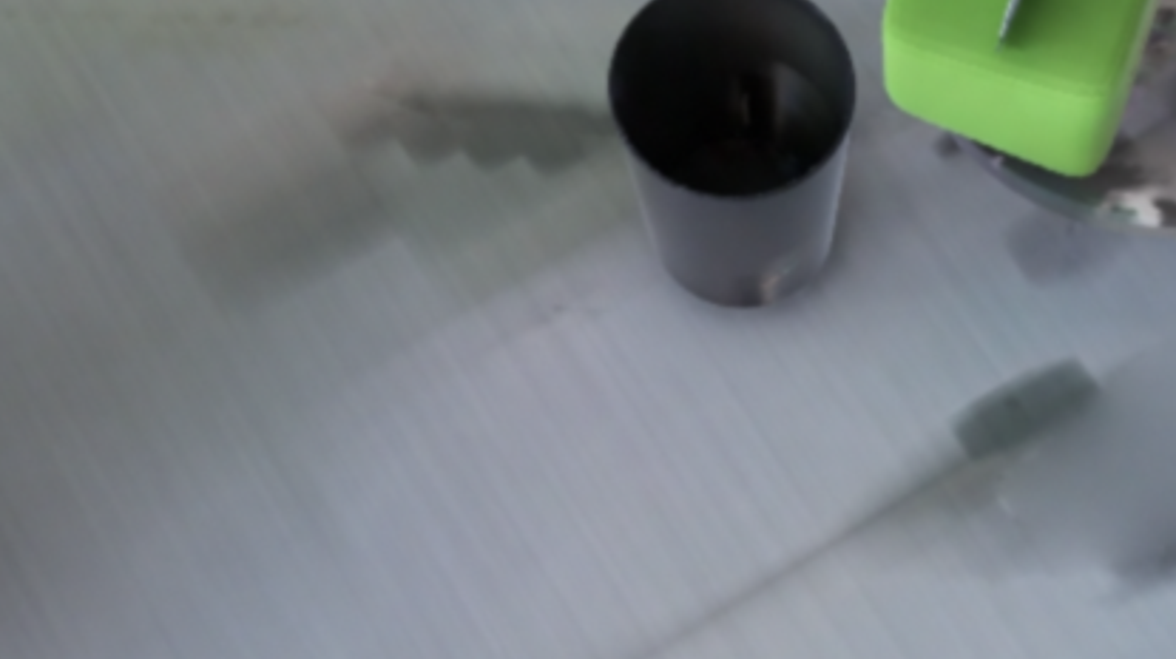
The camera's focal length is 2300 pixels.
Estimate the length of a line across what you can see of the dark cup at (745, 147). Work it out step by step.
Physical span ≈ 7.8 cm
Endpoints: (622, 147), (846, 147)
Span in pixels = 846 − 622 = 224 px
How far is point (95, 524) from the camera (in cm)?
87.8
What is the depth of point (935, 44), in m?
0.697
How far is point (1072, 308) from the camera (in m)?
0.894
